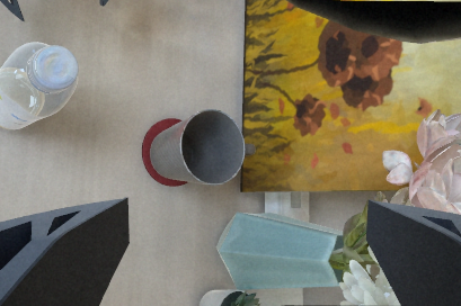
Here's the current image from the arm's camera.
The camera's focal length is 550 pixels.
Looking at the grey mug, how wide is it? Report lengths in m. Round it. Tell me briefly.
Just about 0.12 m.

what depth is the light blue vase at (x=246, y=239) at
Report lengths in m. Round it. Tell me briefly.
Its depth is about 0.67 m.

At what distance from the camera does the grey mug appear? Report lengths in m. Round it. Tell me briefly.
Roughly 0.70 m from the viewpoint.

